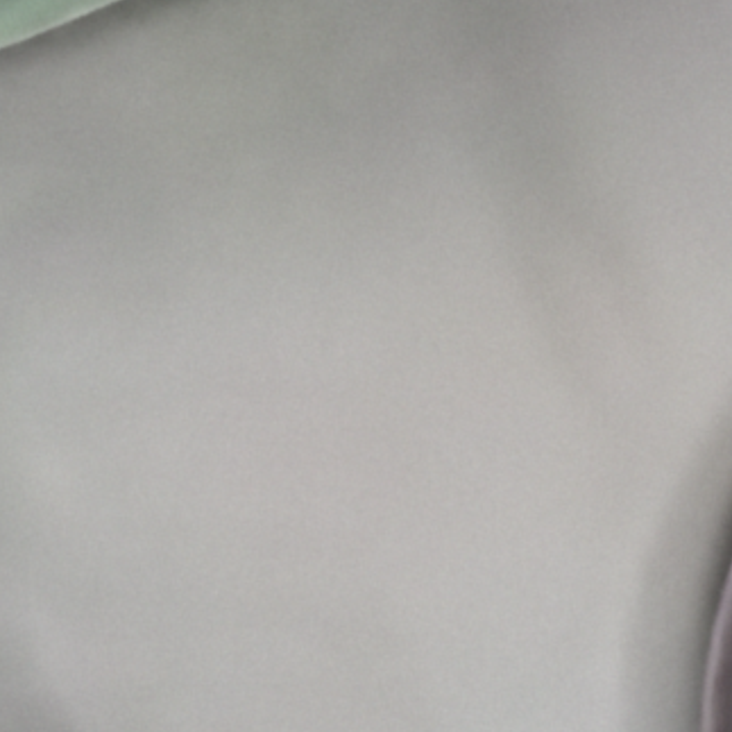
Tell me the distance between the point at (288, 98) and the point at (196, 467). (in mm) 90 mm
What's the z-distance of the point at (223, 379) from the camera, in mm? 295 mm
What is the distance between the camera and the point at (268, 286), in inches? 11.6 in
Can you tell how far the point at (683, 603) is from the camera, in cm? 28.3 cm
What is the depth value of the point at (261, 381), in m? 0.294 m
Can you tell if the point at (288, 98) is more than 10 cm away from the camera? yes
